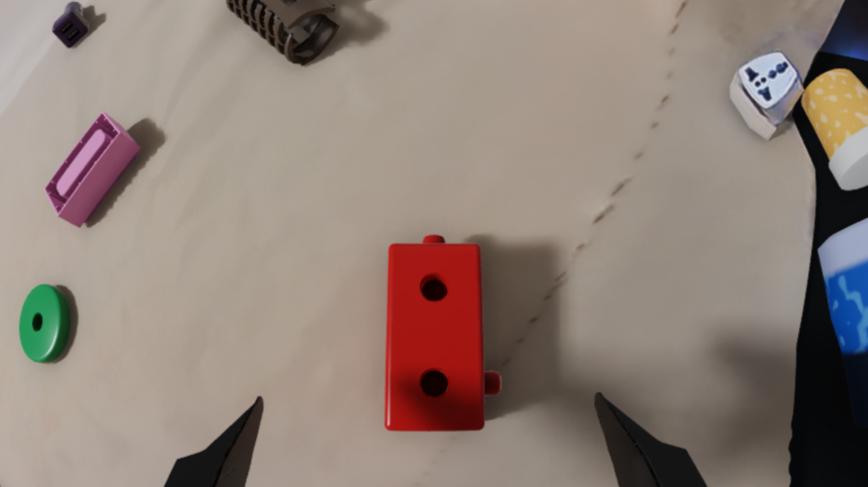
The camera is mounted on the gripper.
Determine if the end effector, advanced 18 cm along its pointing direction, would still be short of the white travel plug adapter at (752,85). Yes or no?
No
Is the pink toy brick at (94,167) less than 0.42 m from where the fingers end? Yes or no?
Yes
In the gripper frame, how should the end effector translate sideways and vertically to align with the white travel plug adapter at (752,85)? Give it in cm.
Right by 19.8 cm and up by 8.3 cm
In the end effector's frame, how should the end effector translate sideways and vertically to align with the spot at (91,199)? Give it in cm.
Left by 19.5 cm and up by 1.5 cm
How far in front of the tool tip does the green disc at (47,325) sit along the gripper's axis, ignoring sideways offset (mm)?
75 mm
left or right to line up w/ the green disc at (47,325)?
Left
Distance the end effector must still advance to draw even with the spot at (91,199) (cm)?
12.3 cm
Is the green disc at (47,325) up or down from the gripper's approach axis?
Down
